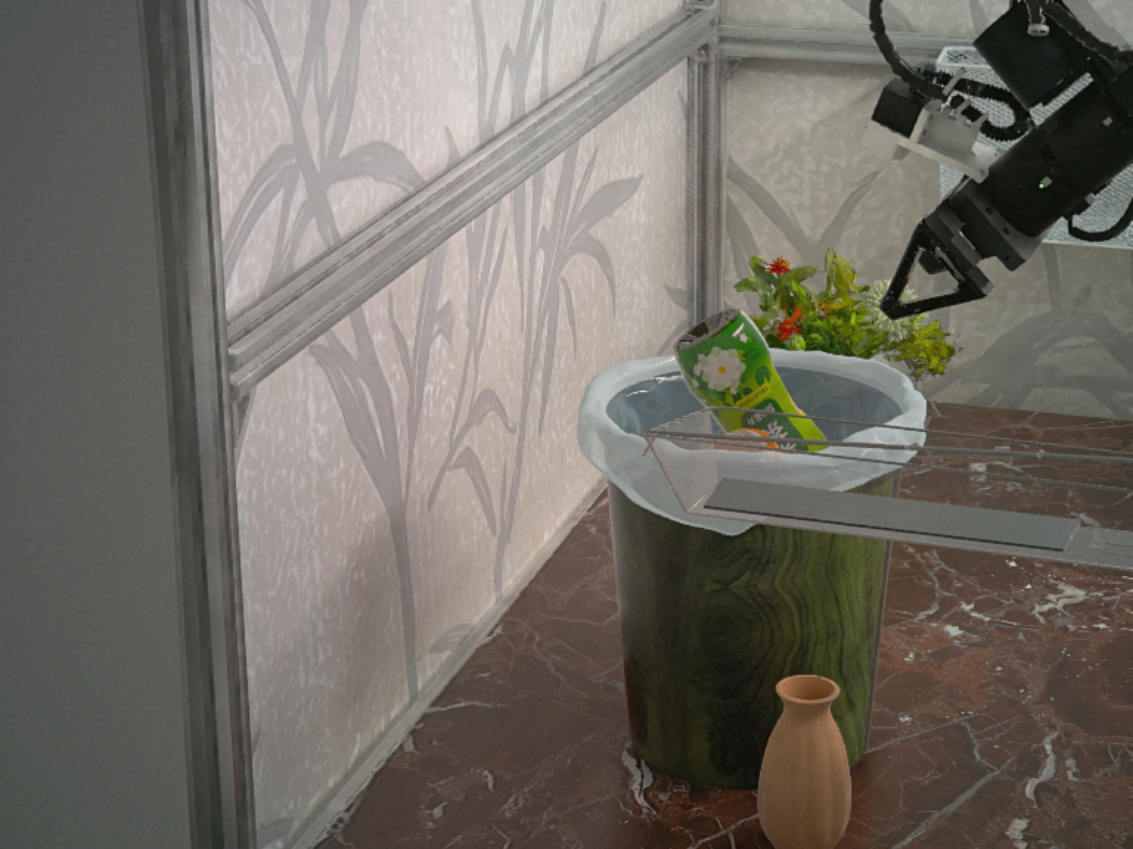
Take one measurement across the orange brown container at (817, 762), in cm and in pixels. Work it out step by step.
Actual span: about 5.9 cm
Endpoints: (763, 762), (848, 762)
Span in the image = 848 - 763 = 85 px
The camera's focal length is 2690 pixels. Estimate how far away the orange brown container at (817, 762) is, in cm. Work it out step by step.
Depth = focal length * actual span / span in the image = 2690 * 5.9 / 85 = 186.7 cm
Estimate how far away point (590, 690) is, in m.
2.120
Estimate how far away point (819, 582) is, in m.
1.899
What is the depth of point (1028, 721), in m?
2.065
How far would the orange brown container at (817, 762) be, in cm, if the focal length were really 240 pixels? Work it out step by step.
Depth = focal length * actual span / span in the image = 240 * 5.9 / 85 = 16.7 cm
